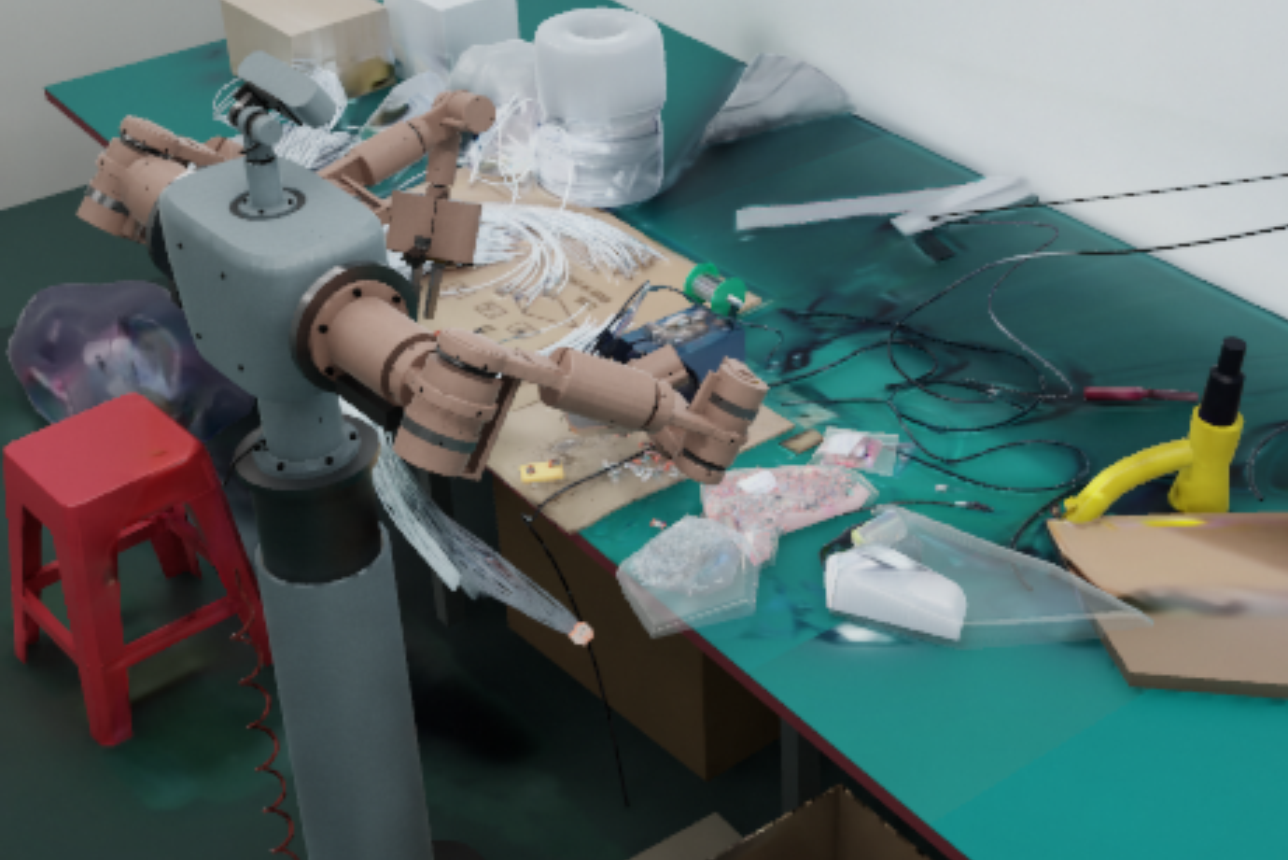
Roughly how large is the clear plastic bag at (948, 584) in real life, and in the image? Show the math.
Physical size ≈ 37.5 cm
Edges: (840, 553), (1109, 630)
Size in pixels = sqrt((1109 - 840)^2 + (630 - 553)^2) = 280 px
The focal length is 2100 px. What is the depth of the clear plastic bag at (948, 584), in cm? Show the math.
Depth = focal length * physical size / size in pixels = 2100 * 37.5 / 280 = 281.2 cm
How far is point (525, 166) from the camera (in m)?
3.917
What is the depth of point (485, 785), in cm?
360.4
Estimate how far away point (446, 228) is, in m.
3.316
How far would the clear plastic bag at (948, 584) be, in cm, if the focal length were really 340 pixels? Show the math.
Depth = focal length * physical size / size in pixels = 340 * 37.5 / 280 = 45.5 cm
